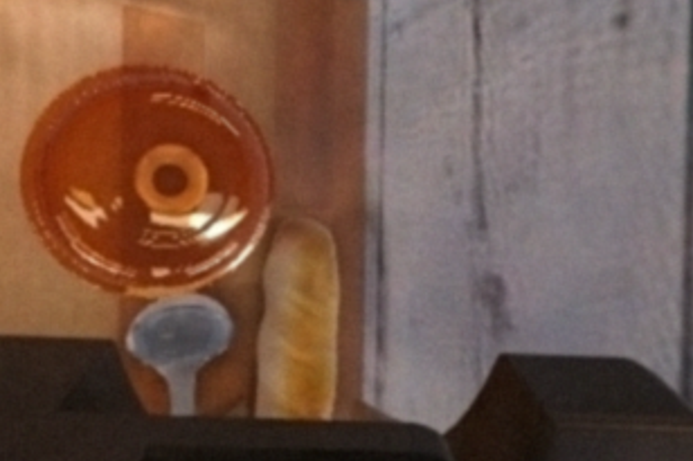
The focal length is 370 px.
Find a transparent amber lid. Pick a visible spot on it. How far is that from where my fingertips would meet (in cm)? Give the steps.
Where the fingertips would meet: at (299, 408), depth ≈ 14.5 cm
Transparent amber lid: at (102, 196), depth ≈ 12.0 cm
Ahead = object depth - fingertip depth = 12.0 - 14.5 = -2.5 cm
Right of the fingertips ≈ -6.3 cm
Down from the fingertips ≈ -8.3 cm
Straight-line distance = √(ahead² + right² + down²) = √((-2.5)² + (-6.3)² + (-8.3)²) = 10.7 cm
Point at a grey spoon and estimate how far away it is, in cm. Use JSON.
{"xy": [192, 322], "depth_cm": 14.4}
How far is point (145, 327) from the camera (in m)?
0.133
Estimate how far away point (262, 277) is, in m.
0.161
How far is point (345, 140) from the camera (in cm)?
17.8
